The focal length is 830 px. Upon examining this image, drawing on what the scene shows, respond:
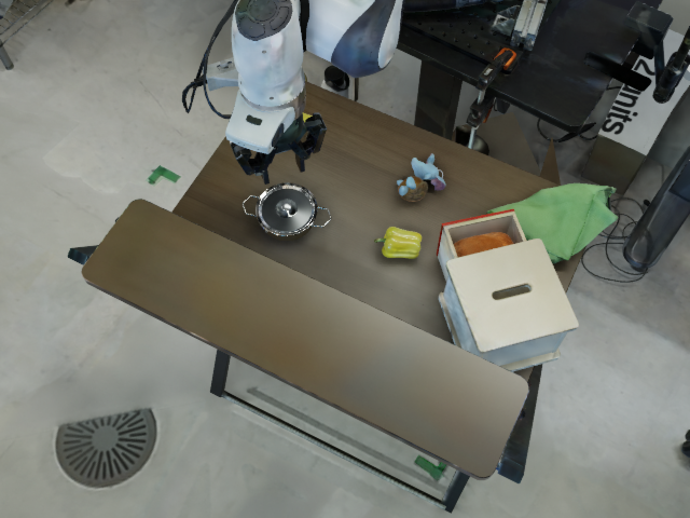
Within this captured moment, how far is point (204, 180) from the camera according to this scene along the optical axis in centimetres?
139.1

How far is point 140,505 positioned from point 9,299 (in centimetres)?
63.6

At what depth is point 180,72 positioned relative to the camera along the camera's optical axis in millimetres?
2403

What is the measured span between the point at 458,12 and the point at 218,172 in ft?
1.76

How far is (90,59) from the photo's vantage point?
95.63 inches

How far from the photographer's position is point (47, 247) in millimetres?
2136

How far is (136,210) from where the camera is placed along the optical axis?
1.21 meters

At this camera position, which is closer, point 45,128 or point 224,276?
point 224,276

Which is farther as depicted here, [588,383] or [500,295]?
[588,383]

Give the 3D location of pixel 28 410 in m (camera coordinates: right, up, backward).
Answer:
(-0.740, -0.354, -1.933)

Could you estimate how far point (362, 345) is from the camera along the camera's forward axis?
1.12 meters

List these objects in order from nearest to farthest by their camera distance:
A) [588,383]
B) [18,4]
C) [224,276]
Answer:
[224,276], [588,383], [18,4]

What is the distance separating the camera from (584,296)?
205.7 centimetres

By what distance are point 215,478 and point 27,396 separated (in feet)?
1.63

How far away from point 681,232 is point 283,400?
43.78 inches

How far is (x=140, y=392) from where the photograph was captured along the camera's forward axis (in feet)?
6.40

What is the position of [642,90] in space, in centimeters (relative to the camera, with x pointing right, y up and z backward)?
(52.0, 29.5, -144.6)
